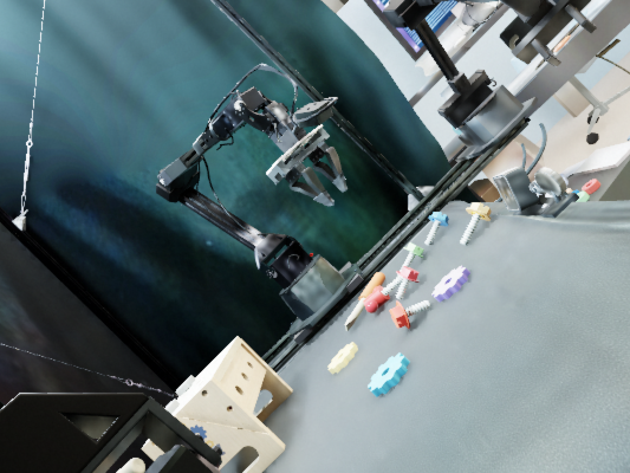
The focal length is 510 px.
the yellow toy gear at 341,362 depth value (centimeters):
70.0
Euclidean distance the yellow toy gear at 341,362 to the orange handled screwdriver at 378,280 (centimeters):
24.1
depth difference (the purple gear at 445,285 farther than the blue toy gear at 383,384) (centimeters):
9.0
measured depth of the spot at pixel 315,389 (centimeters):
73.3
